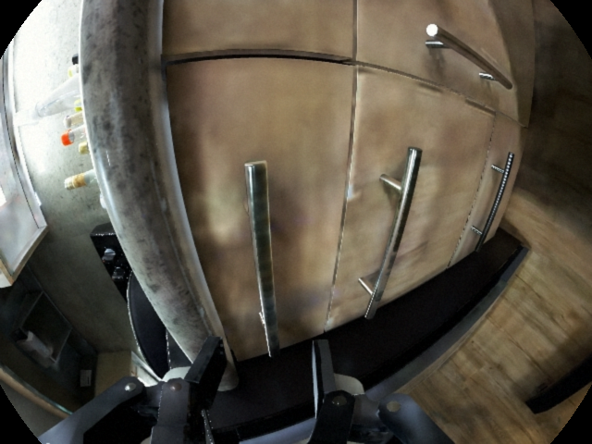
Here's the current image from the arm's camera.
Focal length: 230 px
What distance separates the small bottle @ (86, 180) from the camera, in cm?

35.9 centimetres

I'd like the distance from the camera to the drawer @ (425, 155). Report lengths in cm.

21.0 centimetres

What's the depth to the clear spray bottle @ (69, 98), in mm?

179 millimetres

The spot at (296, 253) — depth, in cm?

20.3 centimetres

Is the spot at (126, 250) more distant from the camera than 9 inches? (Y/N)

N

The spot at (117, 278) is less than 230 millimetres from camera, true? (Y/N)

N

